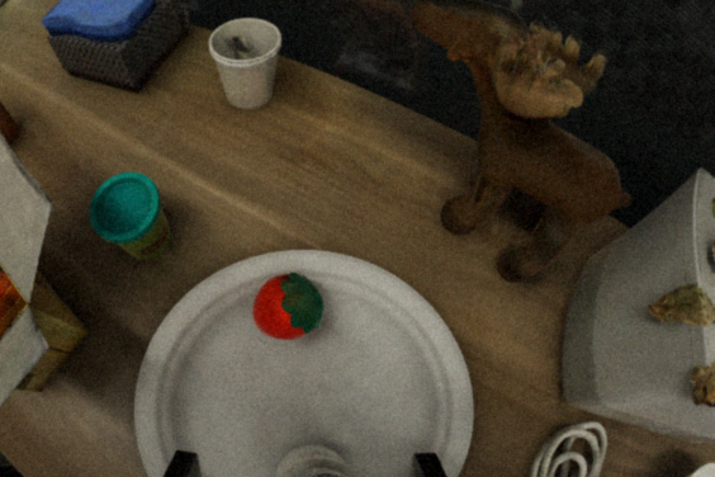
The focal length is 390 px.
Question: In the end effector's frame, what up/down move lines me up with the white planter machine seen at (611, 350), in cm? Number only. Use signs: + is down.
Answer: 1.1

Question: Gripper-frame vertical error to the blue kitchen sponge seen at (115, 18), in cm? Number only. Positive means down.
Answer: -24.9

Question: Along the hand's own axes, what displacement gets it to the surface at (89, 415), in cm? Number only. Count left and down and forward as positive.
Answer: (15.4, 6.5, 10.6)

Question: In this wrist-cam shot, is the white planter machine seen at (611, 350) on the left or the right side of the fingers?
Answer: right

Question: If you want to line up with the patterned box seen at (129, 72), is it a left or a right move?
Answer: left

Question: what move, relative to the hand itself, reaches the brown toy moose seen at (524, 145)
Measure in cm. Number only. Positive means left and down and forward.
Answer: (-12.9, -12.0, 9.8)

